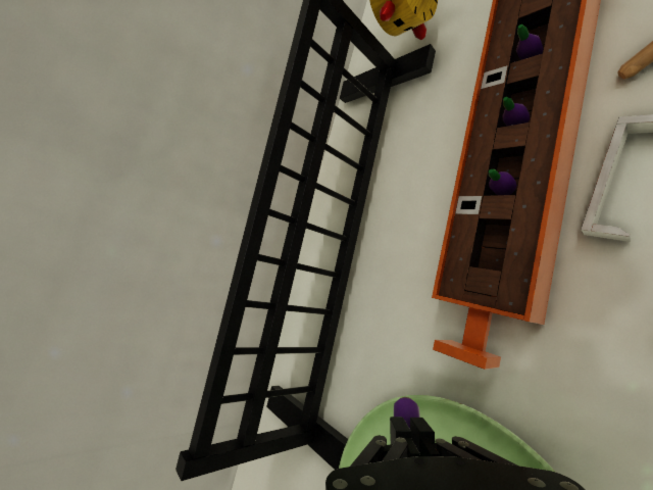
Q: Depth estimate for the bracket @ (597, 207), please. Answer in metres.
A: 0.19 metres
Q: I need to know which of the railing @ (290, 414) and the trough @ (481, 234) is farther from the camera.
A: the railing
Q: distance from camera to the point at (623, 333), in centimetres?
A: 18 centimetres
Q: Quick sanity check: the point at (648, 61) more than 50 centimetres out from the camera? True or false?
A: false
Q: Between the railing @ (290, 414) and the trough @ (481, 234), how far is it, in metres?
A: 0.28 metres
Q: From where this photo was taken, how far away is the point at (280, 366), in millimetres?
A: 400 millimetres
